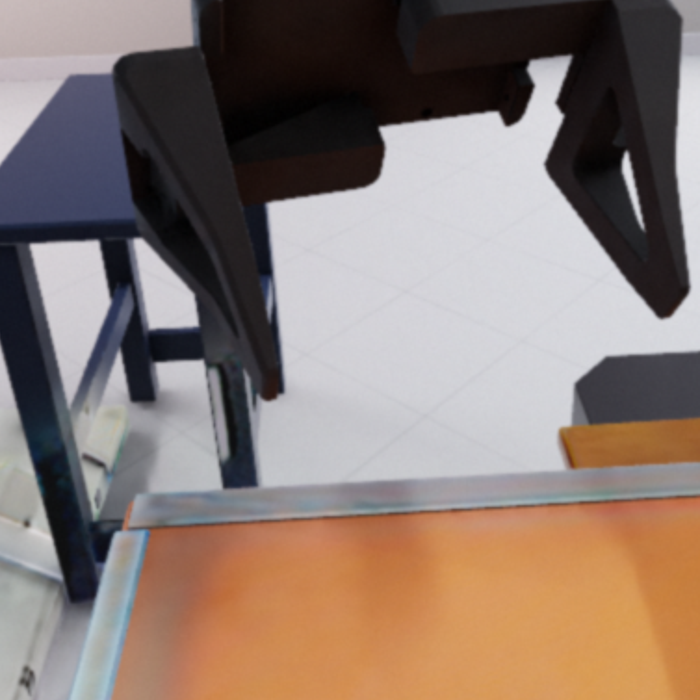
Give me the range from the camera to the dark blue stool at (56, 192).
Around 1095 millimetres.
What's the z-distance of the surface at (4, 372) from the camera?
Around 1859 millimetres.
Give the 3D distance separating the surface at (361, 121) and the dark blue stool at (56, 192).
Around 903 millimetres.
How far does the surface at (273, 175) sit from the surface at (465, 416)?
Around 1436 millimetres.
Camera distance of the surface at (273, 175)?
Around 265 millimetres.
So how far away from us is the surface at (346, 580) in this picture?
Around 240 millimetres.
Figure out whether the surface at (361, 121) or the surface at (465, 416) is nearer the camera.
The surface at (361, 121).
